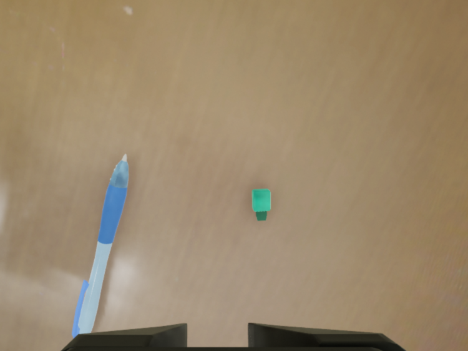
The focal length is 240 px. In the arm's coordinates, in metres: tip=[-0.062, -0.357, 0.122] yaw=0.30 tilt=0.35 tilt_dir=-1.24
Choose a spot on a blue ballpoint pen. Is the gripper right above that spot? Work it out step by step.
Blue ballpoint pen: pixel (110, 226)
Going straight down, the gripper lands at: (213, 277)
Offset right in the image ≈ -0.062 m
Offset up in the image ≈ 0.042 m
Image right, in the arm's axes = (cos(yaw), sin(yaw)) = (cos(0.30), sin(0.30)) = (0.955, 0.296)
Image up, in the arm's axes = (-sin(yaw), cos(yaw)) = (-0.296, 0.955)
Move = offset right × image right + offset up × image up = -0.062 × (0.955, 0.296) + 0.042 × (-0.296, 0.955) = (-0.072, 0.022) m
Target = tip + move = (-0.062, -0.357) + (-0.072, 0.022) = (-0.134, -0.335) m
Distance to move = √((-0.072)² + 0.022²) = 0.075 m
Lined up (within 0.02 m)? 0.075 ≥ 0.02, so no
